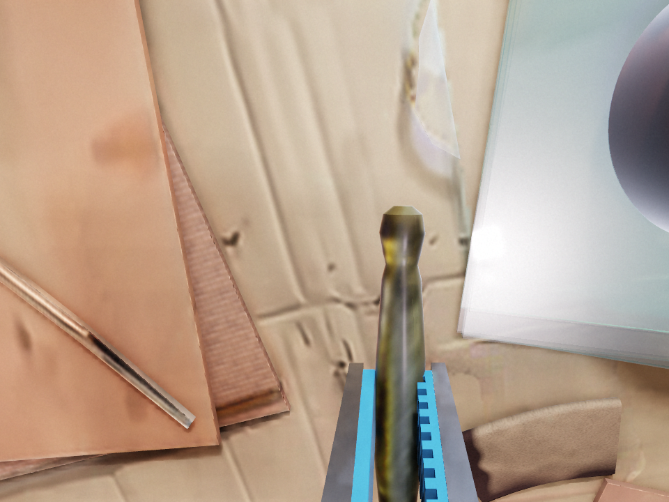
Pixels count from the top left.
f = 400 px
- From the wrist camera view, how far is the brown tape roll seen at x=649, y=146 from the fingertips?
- I estimate 11.2 cm.
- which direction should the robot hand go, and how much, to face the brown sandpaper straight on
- Needs 6.7 cm to the right and 10.3 cm down to point at the brown sandpaper.
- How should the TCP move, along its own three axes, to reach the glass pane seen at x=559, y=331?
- The TCP reaches the glass pane seen at x=559, y=331 after a tool-frame translation of 7.4 cm to the right, 3.3 cm down and 6.7 cm forward.
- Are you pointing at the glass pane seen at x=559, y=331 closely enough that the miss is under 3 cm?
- No.
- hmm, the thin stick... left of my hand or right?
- That's left.
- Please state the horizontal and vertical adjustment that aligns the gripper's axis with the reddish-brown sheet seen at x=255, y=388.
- Aligning the claw with the reddish-brown sheet seen at x=255, y=388 in the end effector's frame takes 6.8 cm to the left and 6.8 cm down.
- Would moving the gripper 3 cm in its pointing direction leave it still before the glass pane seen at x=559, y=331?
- Yes.
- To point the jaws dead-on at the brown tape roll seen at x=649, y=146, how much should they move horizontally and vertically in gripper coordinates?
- In the tool frame, pointing the fingers straight at the brown tape roll seen at x=649, y=146 calls for a shift of 8.3 cm to the right and 5.2 cm up.
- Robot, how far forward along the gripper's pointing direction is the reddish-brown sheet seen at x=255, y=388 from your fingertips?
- 6.8 cm from the fingertips.
